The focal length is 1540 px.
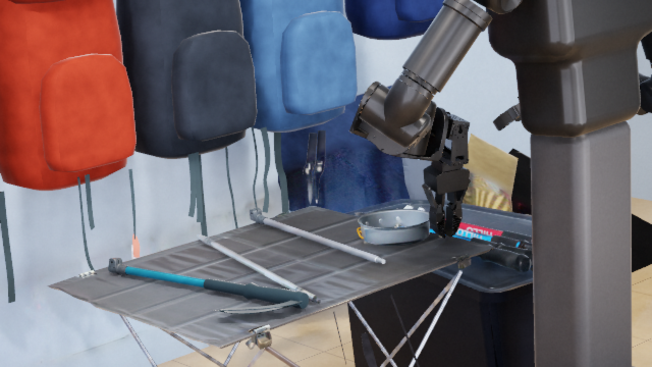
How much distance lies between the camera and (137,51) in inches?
137.17

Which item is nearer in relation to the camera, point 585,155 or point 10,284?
point 585,155

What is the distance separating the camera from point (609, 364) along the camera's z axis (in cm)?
310.0

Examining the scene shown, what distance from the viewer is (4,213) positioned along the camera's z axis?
326.0 cm

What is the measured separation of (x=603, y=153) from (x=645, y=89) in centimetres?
27.2

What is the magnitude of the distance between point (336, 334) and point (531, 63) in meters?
1.568

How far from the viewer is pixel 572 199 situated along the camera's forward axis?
297.2 centimetres

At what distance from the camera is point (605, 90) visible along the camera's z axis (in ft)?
9.674

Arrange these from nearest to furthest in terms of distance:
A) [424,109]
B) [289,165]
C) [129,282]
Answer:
1. [424,109]
2. [129,282]
3. [289,165]

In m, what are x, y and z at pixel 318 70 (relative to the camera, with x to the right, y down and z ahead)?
(-0.018, -0.271, 3.717)

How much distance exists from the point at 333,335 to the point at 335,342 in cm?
5.0

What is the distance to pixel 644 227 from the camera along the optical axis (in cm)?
473.3

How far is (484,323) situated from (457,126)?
1.478 feet

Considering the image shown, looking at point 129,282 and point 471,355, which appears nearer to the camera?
point 129,282

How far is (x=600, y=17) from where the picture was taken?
9.460 feet

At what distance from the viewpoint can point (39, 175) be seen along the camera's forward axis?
3.296 metres

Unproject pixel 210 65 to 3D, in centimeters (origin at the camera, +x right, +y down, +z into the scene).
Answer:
(-26.2, -26.6, 348.9)
